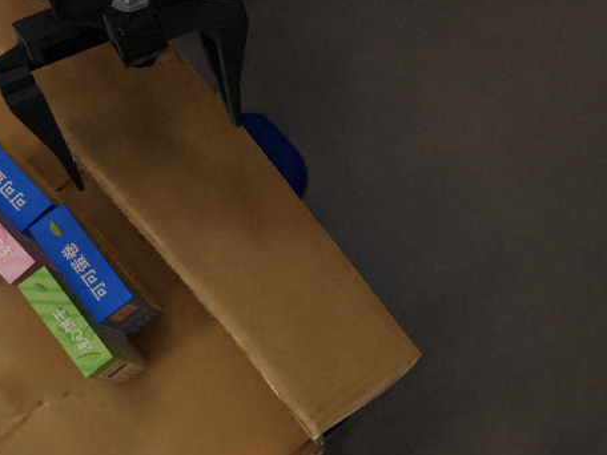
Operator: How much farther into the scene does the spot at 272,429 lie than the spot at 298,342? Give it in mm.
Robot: approx. 171 millimetres
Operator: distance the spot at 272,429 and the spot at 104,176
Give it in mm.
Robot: approx. 287 millimetres
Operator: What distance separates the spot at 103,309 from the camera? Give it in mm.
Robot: approx. 987 millimetres
